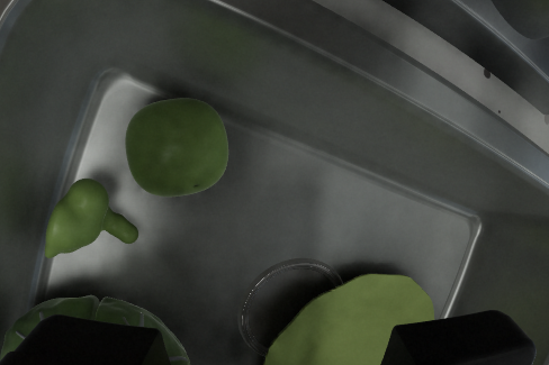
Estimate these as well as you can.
Question: what's the real distance the green vegetable at (82, 207) to the green round fruit at (164, 157)
In m, please. Leave out the unit.
Answer: 0.035

Question: Judging by the image, how wide do you think the green round fruit is? In m, please. Leave out the unit.
Answer: 0.033

